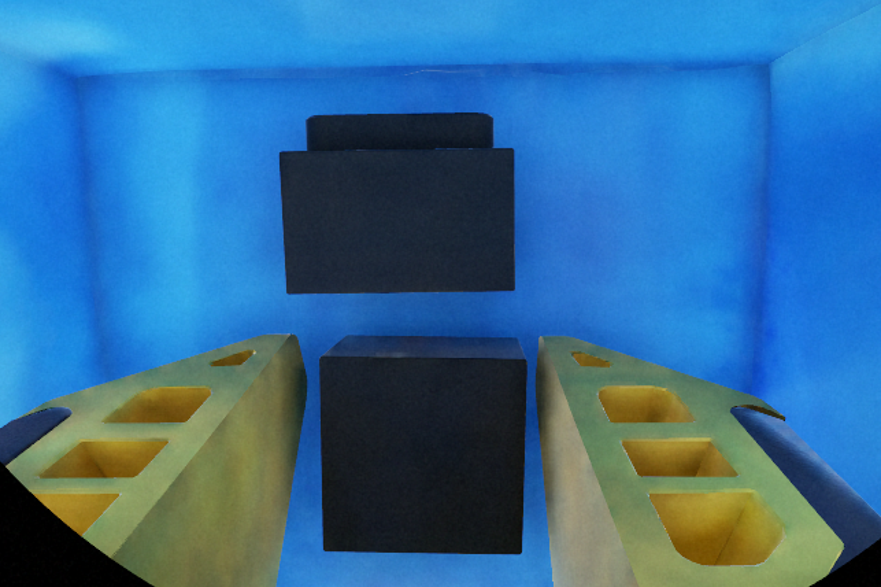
Query: Would you mind estimating how wide the black toy brick at pixel (385,194) is? Report lengths in millimetres.
Result: Around 32 mm
Query: Jaw opening for the black block at pixel (428,449)? Report lengths in millimetres.
Result: Around 31 mm
